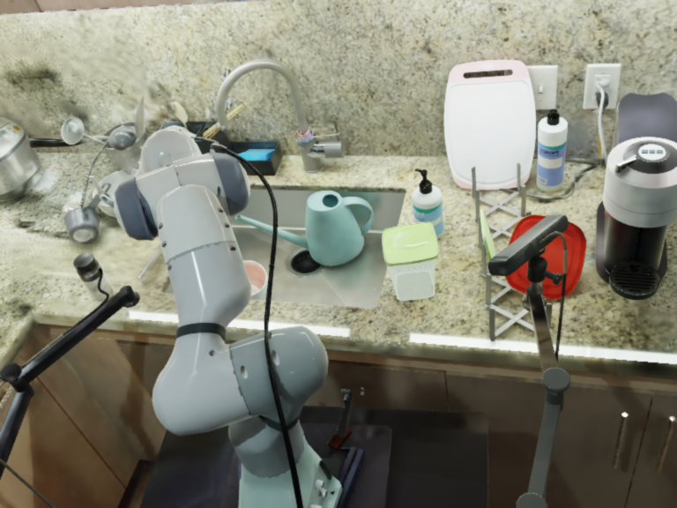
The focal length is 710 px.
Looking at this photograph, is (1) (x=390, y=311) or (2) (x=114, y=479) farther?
(2) (x=114, y=479)

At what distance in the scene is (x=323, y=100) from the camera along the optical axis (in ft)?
5.860

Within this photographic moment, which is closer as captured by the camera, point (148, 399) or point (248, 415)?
point (248, 415)

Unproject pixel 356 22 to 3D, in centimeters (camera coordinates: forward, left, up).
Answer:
(160.8, -4.1, 52.1)

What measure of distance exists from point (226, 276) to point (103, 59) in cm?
108.7

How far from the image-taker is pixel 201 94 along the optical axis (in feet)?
6.107

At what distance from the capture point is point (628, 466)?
5.267 feet

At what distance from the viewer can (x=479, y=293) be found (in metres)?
1.492

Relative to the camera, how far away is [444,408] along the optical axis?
1.608 metres

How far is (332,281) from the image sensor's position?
71.07 inches

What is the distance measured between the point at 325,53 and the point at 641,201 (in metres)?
0.809

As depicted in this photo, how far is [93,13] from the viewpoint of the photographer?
175.4cm

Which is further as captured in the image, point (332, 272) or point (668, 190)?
point (332, 272)

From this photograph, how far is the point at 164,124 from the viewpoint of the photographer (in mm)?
1949

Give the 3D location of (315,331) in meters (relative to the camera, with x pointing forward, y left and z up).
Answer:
(1.495, 0.049, -0.161)

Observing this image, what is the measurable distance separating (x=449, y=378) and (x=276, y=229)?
625mm

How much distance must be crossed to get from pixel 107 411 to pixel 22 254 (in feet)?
1.678
